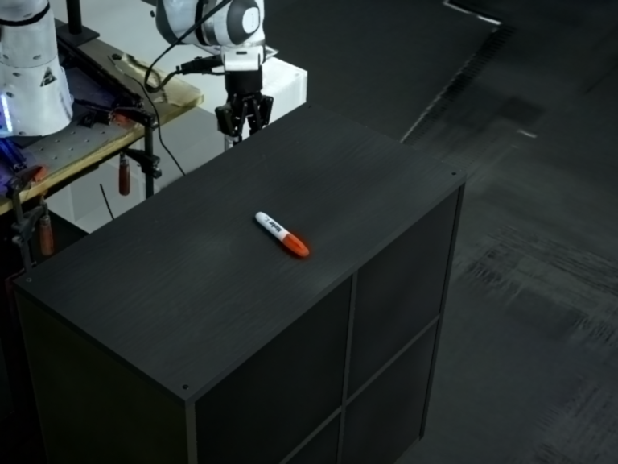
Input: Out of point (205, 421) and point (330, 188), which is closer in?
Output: point (205, 421)
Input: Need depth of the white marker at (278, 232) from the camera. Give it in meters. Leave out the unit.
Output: 1.7
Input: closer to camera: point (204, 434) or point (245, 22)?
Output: point (204, 434)
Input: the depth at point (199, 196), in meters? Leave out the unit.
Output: 1.8
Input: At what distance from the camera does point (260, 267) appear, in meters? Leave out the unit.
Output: 1.7
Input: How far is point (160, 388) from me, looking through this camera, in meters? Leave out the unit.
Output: 1.5
